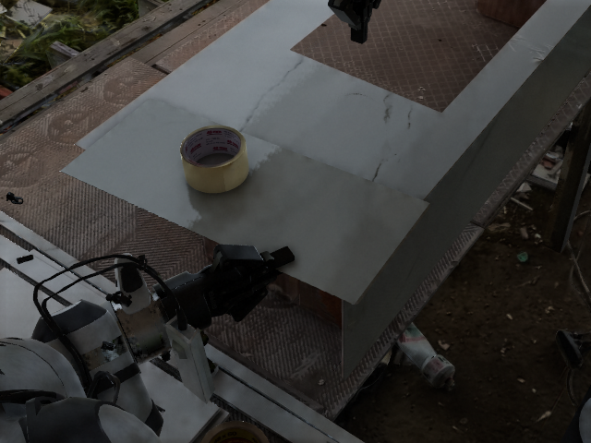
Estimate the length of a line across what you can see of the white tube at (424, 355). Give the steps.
Actual size ≈ 6.6 cm
Opposite edges: (416, 364), (433, 348)
Apparent size = √((433 - 416)² + (364 - 348)²) = 23 px
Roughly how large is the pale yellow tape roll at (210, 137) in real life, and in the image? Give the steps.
Actual size ≈ 9.0 cm
Opposite edges: (182, 163), (247, 155)
Apparent size = √((247 - 182)² + (163 - 155)²) = 65 px
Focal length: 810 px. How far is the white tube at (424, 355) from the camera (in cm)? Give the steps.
Distance = focal length · actual size / apparent size = 810 · 6.6 / 23 = 232.4 cm
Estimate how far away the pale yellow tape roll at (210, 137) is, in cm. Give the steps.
Distance = focal length · actual size / apparent size = 810 · 9.0 / 65 = 112.2 cm
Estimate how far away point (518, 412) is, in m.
2.267
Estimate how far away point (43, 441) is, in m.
0.458
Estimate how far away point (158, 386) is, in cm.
122.2
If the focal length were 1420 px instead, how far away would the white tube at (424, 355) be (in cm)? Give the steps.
Distance = focal length · actual size / apparent size = 1420 · 6.6 / 23 = 407.5 cm
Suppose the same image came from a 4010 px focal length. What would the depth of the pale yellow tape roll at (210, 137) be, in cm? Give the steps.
Distance = focal length · actual size / apparent size = 4010 · 9.0 / 65 = 555.2 cm
